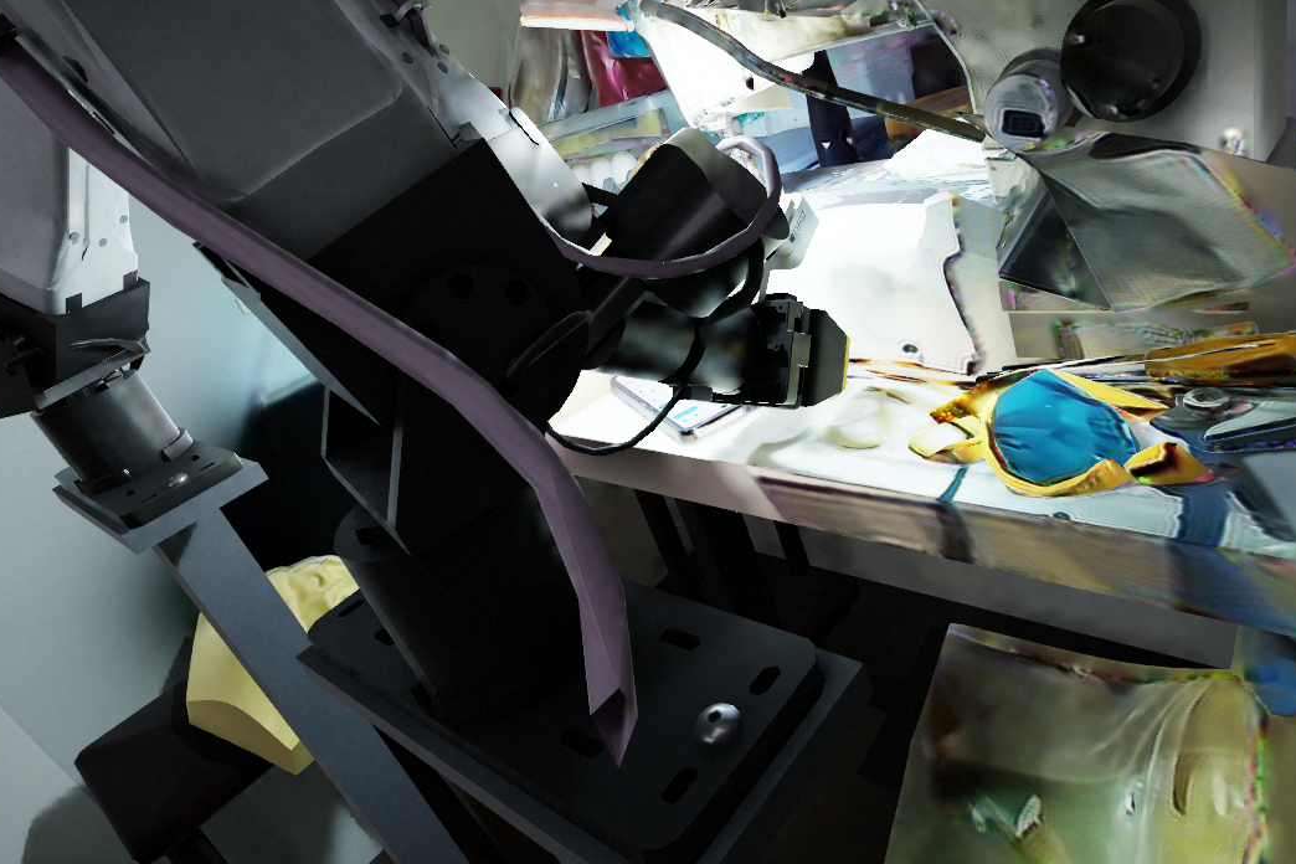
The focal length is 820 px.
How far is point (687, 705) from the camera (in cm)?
21.7
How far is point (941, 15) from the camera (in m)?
0.440
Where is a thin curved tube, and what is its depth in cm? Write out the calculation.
Location: (648, 9)
Edge pixels: (639, 8), (927, 128)
Apparent span = √((927 − 639)² + (128 − 8)²) = 312 px
Physical span ≈ 17.5 cm
Depth = focal length × physical span / apparent span = 820 × 17.5 / 312 = 46.0 cm
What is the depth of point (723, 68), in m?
0.550
